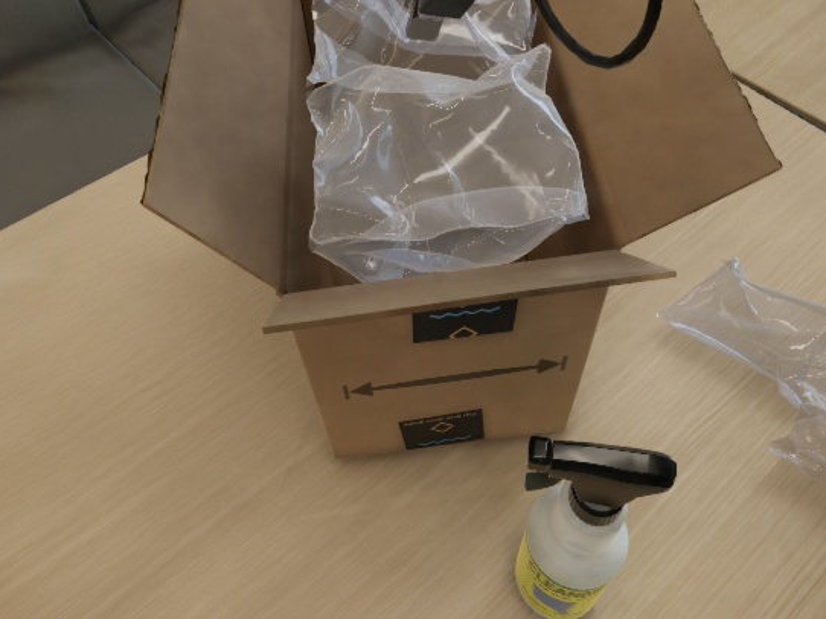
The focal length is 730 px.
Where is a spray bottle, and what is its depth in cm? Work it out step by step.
Position in the image: (558, 564)
Edges: (524, 536), (617, 572)
Size in pixels = √((617 − 524)² + (572 − 536)²) = 100 px
Real size ≈ 6.3 cm
Distance = focal length × real size / size in pixels = 730 × 6.3 / 100 = 46.0 cm
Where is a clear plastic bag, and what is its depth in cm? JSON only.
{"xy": [820, 351], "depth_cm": 63.1}
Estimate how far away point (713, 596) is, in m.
0.565
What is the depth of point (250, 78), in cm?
50.5
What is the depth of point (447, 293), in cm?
36.1
